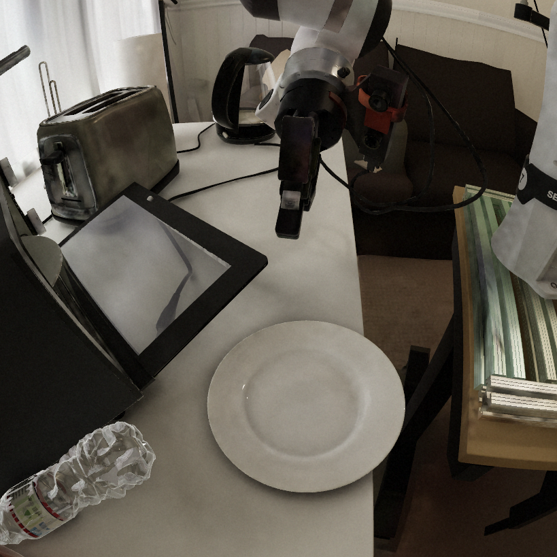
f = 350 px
(1) I want to know how far the crushed clear plastic water bottle @ x=57, y=487 is from the camera.
Solution: 18.7 centimeters
(2) I want to know how far the white plate @ x=294, y=378 is from the camera.
Solution: 31.2 centimeters
(3) I want to know how far the surface at x=246, y=530 is from the camera.
Solution: 21.5 centimeters
(4) I want to know how far the surface at x=343, y=543 is from the camera.
Solution: 20.4 centimeters
(5) I want to know how far the surface at x=489, y=499 is from the camera.
Solution: 76.0 centimeters
(6) I want to know how far the surface at x=542, y=412 is from the camera.
Solution: 26.7 centimeters
